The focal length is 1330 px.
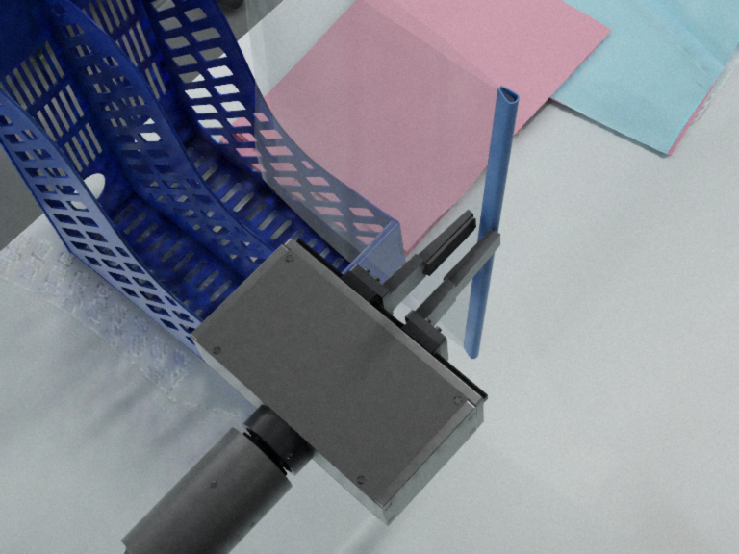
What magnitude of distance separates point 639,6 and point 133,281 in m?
0.55

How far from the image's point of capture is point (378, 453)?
72.5 centimetres

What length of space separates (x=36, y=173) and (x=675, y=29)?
1.963ft

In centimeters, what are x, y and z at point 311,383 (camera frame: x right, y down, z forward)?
(-3.2, 5.9, 74.5)

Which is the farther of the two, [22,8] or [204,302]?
[204,302]

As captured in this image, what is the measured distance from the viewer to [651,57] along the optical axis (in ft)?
4.05

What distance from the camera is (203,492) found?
2.369 feet

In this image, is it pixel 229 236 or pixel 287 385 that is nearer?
pixel 287 385

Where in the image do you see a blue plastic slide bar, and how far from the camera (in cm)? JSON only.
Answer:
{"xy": [506, 134], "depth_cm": 70.8}

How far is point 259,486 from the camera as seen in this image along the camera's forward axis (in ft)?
2.39

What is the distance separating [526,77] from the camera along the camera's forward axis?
4.032 ft

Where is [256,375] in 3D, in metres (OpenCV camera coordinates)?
(-0.063, 0.055, 0.749)

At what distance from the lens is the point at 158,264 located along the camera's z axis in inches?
46.31

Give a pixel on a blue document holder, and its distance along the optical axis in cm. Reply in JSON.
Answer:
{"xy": [69, 224], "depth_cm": 109.3}

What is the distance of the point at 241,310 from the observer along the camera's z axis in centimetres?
76.6

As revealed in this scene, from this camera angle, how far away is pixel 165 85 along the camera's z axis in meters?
1.16

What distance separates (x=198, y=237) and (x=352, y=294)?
1.417 ft

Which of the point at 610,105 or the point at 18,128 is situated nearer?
the point at 18,128

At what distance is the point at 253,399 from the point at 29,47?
14.86 inches
